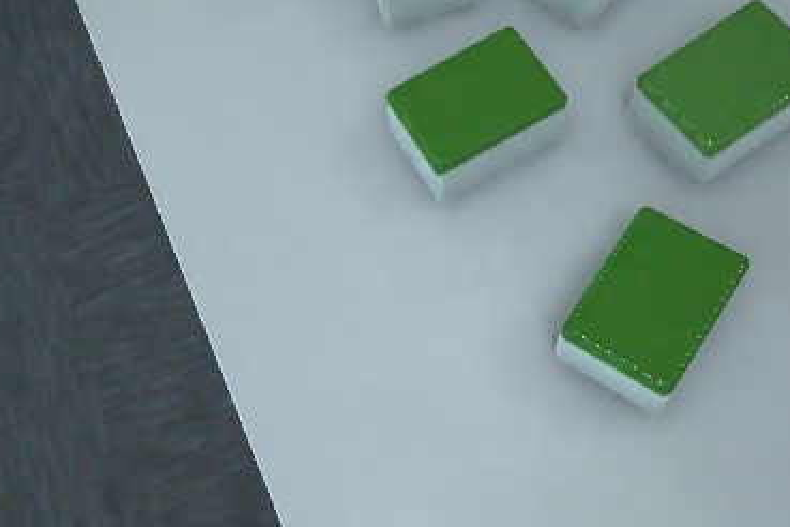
would the green mahjong tile seen at (658, 318) be more than 20 millimeters across
yes
how long is the green mahjong tile seen at (658, 318) actually, not in the image
around 56 millimeters
Estimate the distance from the camera to the green mahjong tile seen at (658, 318).
around 300 millimeters
